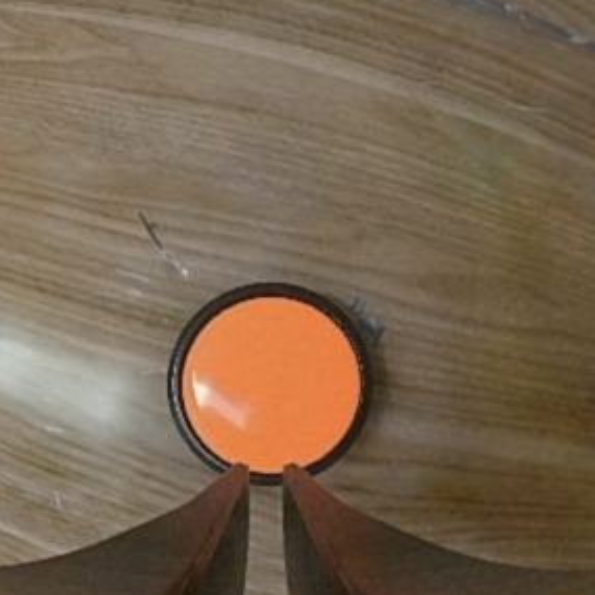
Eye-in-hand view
<question>Give me the range from the camera to the surface at (432,191).</question>
<answer>Somewhere near 26.3 centimeters.</answer>
<question>Give me the depth of the surface at (384,57).</question>
<answer>Estimated at 27.1 centimeters.</answer>
<question>I want to know how far the orange button near (288,373) is from the camera.</question>
<answer>Looks like 20.7 centimeters.</answer>
